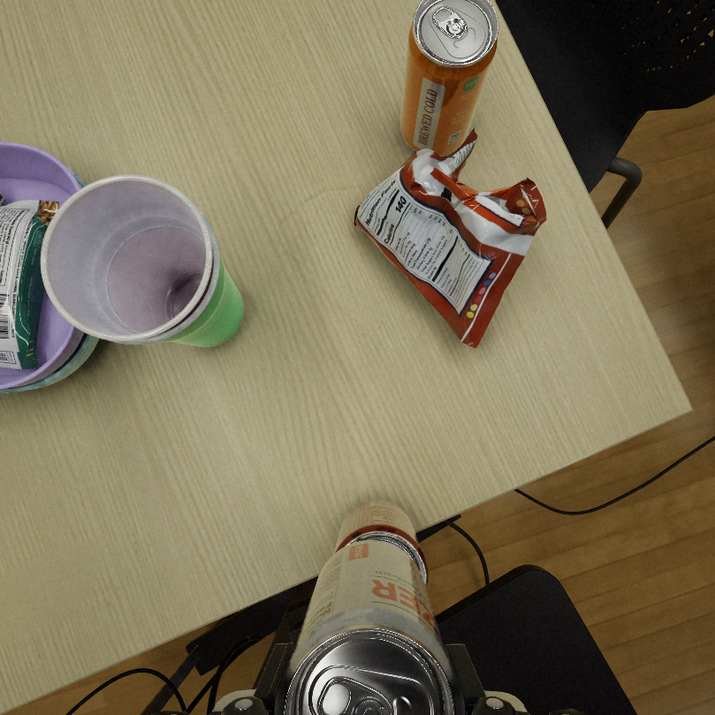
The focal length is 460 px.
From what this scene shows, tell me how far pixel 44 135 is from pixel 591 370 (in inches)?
19.61

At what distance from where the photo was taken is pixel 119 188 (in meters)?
0.270

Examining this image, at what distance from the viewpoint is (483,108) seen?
0.405m

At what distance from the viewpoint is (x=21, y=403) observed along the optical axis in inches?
15.00

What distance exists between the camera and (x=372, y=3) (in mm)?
421

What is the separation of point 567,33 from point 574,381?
0.613m

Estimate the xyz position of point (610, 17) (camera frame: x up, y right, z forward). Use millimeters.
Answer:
(444, 333, 623)

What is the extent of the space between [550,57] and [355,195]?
1.802ft

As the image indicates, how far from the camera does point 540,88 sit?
0.733 meters

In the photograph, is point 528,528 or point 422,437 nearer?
point 422,437

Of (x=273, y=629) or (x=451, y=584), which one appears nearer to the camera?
(x=273, y=629)

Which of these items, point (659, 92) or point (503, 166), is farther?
point (659, 92)

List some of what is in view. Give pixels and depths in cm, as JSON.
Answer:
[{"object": "red candy bag", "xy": [414, 209], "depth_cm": 32.6}, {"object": "orange soda can", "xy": [437, 96], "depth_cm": 32.2}, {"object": "seltzer can", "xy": [350, 658], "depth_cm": 14.3}, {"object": "green cup", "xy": [225, 298], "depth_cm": 31.3}]

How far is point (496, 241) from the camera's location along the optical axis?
0.307 m

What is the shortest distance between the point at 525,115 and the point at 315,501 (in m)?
0.368

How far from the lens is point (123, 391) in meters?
0.380

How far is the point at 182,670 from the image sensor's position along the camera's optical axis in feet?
1.728

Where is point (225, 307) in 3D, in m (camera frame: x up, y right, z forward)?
(0.033, -0.089, 0.320)
